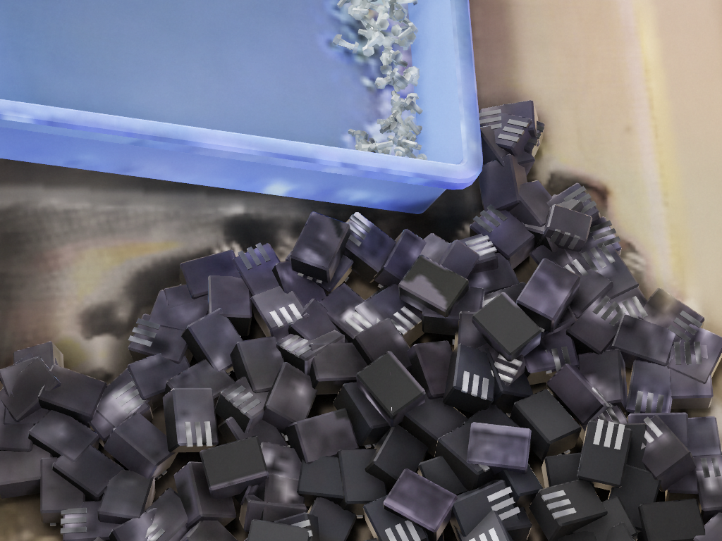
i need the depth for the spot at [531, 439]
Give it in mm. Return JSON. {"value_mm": 560}
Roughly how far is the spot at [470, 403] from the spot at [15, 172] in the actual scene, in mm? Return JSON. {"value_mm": 168}
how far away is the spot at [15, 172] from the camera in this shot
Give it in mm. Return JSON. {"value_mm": 625}
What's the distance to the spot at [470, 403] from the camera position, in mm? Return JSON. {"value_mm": 564}
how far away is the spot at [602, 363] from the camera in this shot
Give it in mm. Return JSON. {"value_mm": 575}
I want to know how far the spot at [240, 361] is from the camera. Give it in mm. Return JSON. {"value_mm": 572}
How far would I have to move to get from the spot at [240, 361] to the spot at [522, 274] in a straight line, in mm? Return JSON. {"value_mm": 93}
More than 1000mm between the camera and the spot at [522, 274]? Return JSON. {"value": false}
